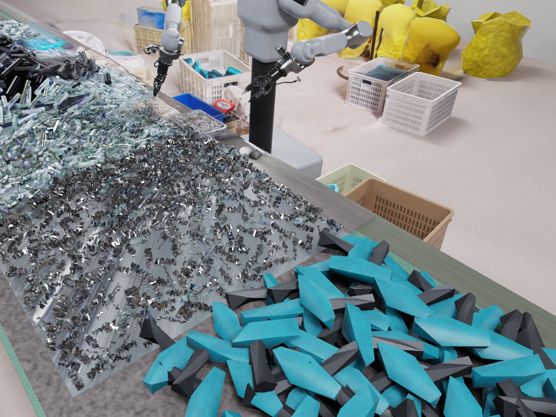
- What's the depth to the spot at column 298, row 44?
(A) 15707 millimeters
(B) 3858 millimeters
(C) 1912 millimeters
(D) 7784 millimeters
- (C) 1912 millimeters
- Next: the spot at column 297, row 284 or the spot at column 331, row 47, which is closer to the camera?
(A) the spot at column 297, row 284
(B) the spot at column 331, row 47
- (A) the spot at column 297, row 284
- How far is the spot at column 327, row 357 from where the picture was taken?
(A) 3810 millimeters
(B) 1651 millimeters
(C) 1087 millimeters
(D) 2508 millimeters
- (C) 1087 millimeters
